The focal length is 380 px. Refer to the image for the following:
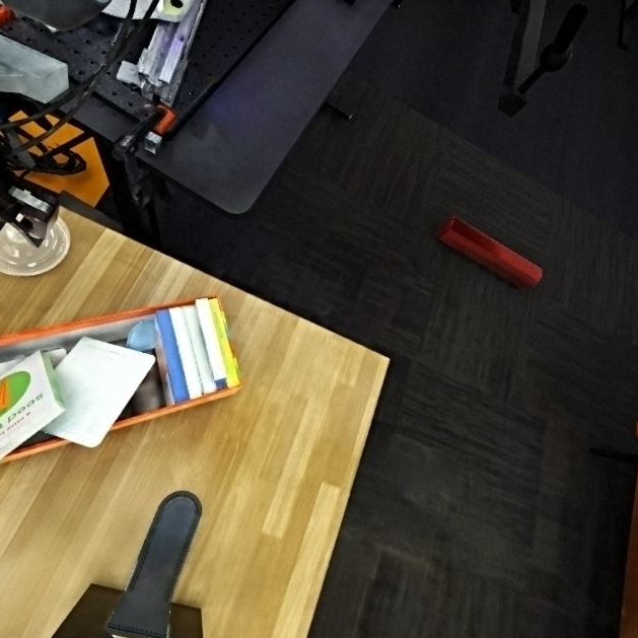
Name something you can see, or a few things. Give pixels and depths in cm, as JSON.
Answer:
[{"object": "black bookend", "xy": [150, 578], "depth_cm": 41.0}, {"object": "white book", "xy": [97, 394], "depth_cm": 36.2}]

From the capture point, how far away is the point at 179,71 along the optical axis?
1.817 ft

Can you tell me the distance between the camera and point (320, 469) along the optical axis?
495 mm

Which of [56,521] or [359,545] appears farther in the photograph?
[359,545]

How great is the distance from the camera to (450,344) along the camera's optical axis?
1.490 meters

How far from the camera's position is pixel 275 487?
0.473 meters

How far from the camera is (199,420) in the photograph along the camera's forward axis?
0.468m

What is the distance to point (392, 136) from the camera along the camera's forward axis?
169.3 centimetres

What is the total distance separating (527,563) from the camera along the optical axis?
1341 millimetres

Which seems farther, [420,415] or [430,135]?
[430,135]

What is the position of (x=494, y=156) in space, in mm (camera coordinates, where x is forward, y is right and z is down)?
(1855, 860, -796)

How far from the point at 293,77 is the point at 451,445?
1251 millimetres

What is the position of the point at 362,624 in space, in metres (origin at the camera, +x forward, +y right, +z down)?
(1.135, 0.130, 0.911)

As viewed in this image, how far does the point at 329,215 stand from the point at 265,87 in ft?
2.818

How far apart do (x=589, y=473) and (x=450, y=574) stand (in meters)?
0.738

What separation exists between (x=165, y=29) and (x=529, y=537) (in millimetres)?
1756

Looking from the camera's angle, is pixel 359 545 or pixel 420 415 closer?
pixel 359 545

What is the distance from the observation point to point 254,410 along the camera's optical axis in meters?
0.490
